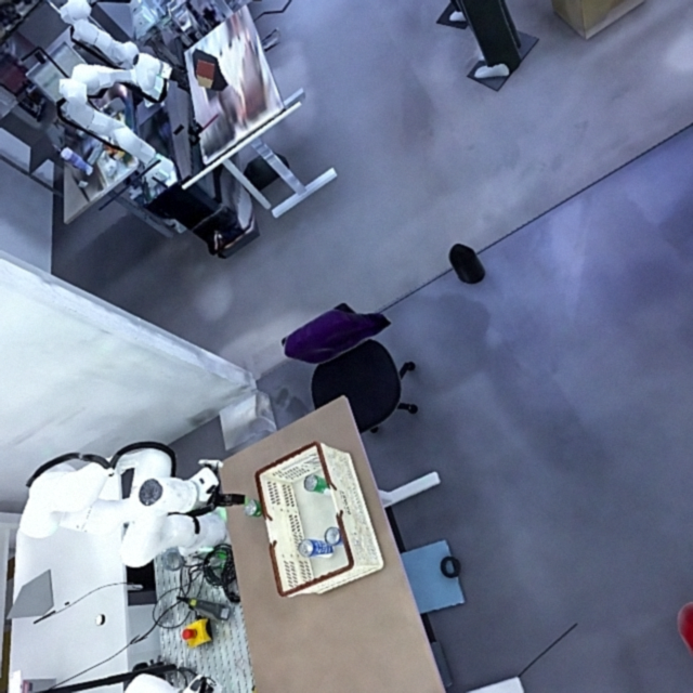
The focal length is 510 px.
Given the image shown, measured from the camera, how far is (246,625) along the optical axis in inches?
66.47

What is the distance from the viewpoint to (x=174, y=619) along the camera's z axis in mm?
1978

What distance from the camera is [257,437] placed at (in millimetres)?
2964

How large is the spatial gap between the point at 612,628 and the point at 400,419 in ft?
4.057

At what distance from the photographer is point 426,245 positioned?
116.65 inches

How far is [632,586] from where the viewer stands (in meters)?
1.938

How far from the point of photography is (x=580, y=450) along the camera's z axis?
2.189 metres

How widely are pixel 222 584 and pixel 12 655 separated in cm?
111.2

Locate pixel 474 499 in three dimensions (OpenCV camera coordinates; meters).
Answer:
(0.588, 0.702, 2.330)

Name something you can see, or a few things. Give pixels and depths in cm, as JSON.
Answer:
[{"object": "emergency stop button", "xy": [193, 631], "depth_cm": 183.3}, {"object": "cream shopping basket", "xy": [351, 563], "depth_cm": 137.2}]

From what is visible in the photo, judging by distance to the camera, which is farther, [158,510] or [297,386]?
[297,386]

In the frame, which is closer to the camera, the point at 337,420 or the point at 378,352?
the point at 337,420

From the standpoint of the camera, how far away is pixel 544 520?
7.098ft

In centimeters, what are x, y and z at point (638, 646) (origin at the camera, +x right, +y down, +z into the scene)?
(107.2, 110.4, 186.8)

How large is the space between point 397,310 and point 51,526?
196.3 centimetres

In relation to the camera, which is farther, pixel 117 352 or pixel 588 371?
pixel 117 352

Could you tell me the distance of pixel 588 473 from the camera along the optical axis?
214.4 cm

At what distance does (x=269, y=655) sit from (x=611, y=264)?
85.76 inches
